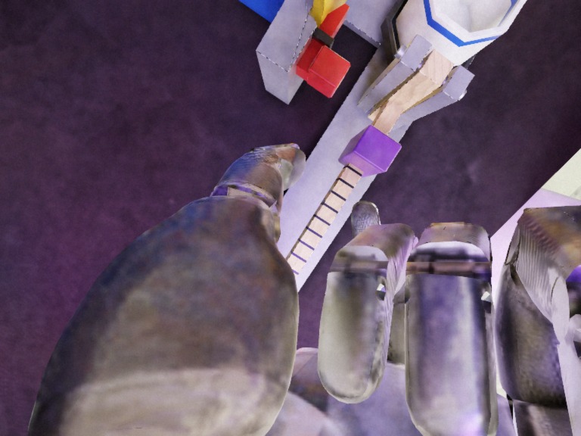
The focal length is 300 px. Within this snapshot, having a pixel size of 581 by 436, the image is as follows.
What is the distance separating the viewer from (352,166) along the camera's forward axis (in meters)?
0.20

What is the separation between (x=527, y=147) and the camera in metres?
0.28

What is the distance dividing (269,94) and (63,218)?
0.22 meters

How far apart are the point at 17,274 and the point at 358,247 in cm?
35.3

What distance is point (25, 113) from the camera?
26.8 cm

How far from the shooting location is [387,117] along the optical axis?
203mm

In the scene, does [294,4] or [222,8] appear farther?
[222,8]

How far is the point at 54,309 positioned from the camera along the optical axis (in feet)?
0.96

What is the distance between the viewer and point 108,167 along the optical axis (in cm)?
27.4

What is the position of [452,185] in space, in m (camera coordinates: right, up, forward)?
(0.151, 0.030, 0.279)

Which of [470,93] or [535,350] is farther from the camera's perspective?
[470,93]

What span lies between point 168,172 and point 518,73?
1.073ft

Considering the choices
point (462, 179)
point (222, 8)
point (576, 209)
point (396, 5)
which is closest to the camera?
point (576, 209)

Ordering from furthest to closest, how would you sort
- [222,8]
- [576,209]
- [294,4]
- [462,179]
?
1. [462,179]
2. [222,8]
3. [294,4]
4. [576,209]

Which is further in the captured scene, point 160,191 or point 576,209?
point 160,191

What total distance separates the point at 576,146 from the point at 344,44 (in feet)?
0.76

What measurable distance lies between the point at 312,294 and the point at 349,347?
9.27 inches

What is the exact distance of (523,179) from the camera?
0.28 meters

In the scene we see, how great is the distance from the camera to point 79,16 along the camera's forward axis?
257 millimetres

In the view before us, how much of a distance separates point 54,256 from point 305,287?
24.1 cm

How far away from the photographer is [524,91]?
26.8 centimetres

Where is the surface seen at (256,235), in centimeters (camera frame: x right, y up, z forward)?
(-0.8, -0.4, 6.9)

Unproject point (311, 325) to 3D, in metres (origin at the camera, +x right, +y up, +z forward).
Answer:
(0.021, -0.107, 0.297)
